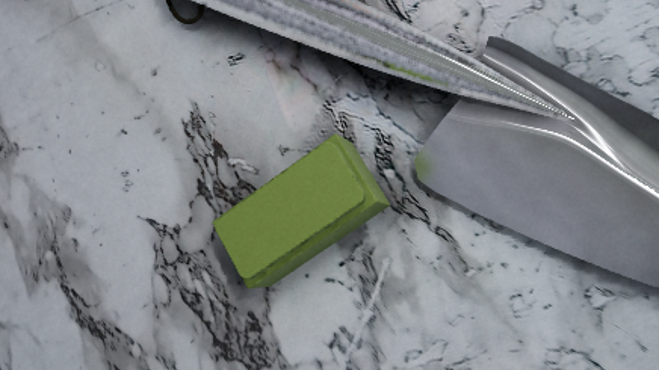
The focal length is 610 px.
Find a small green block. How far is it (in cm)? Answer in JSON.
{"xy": [289, 222], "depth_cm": 23.3}
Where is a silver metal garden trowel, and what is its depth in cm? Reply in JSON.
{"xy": [519, 109], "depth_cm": 22.5}
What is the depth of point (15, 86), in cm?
30.5
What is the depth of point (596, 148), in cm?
21.1
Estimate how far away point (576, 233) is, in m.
0.22
